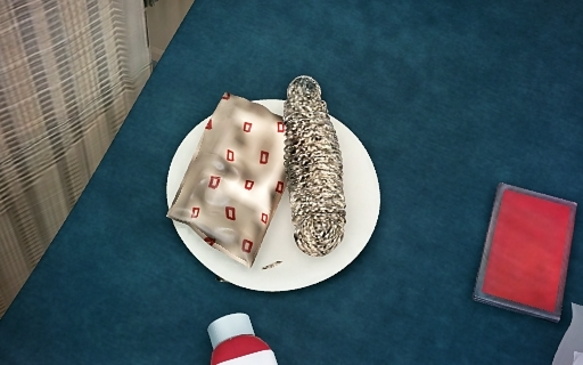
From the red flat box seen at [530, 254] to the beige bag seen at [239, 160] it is 293 mm.
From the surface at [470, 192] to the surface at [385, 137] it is 102 mm.
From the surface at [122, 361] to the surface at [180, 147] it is 220 mm.
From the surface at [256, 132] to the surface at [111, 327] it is 232 mm.
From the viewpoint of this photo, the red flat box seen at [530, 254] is 1150 mm away.
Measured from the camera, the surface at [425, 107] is 1231 mm away.
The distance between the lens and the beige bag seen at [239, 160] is 1148 mm.
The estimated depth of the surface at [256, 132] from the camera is 1161 mm.
